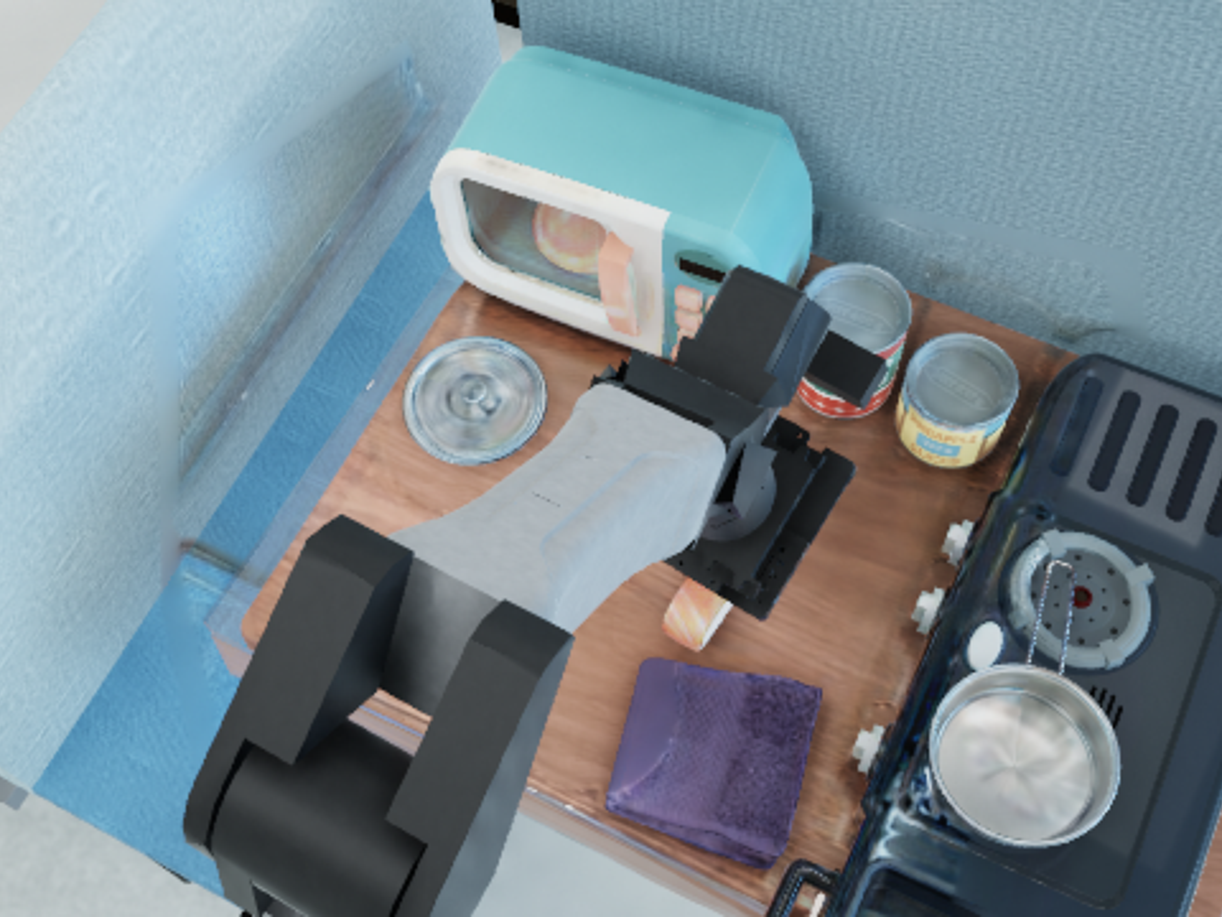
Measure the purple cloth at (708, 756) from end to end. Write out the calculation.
True span ≈ 10.6 cm
Endpoints: (621, 735), (801, 780)
Span in pixels = √((801 - 621)² + (780 - 735)²) = 186 px
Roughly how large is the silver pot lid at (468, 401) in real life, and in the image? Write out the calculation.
True span ≈ 9.6 cm
Endpoints: (402, 401), (547, 401)
Span in pixels = 547 - 402 = 145 px
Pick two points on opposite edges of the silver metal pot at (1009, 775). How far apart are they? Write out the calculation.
True span ≈ 8.8 cm
Endpoints: (929, 733), (1089, 694)
Span in pixels = √((1089 - 929)² + (733 - 694)²) = 165 px
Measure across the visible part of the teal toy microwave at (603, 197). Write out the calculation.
True span ≈ 23.4 cm
Endpoints: (448, 146), (806, 265)
Span in pixels = √((806 - 448)² + (265 - 146)²) = 377 px
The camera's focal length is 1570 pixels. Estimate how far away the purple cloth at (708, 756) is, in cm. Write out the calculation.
Depth = focal length · true span / span in pixels = 1570 · 10.6 / 186 = 89.5 cm
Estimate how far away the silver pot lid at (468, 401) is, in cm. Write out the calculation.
Depth = focal length · true span / span in pixels = 1570 · 9.6 / 145 = 103.9 cm
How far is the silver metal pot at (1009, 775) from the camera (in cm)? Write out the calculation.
Depth = focal length · true span / span in pixels = 1570 · 8.8 / 165 = 83.7 cm
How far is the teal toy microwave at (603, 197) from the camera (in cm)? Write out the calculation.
Depth = focal length · true span / span in pixels = 1570 · 23.4 / 377 = 97.4 cm
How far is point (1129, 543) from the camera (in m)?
0.912
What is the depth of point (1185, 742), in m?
0.858
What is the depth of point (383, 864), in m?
0.486
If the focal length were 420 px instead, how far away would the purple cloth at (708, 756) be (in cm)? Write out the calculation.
Depth = focal length · true span / span in pixels = 420 · 10.6 / 186 = 23.9 cm
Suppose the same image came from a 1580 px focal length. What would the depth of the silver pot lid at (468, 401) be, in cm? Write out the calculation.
Depth = focal length · true span / span in pixels = 1580 · 9.6 / 145 = 104.6 cm
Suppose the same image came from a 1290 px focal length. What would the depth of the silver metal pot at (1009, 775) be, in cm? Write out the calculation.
Depth = focal length · true span / span in pixels = 1290 · 8.8 / 165 = 68.8 cm
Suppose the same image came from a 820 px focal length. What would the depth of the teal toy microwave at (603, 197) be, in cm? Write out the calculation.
Depth = focal length · true span / span in pixels = 820 · 23.4 / 377 = 50.9 cm
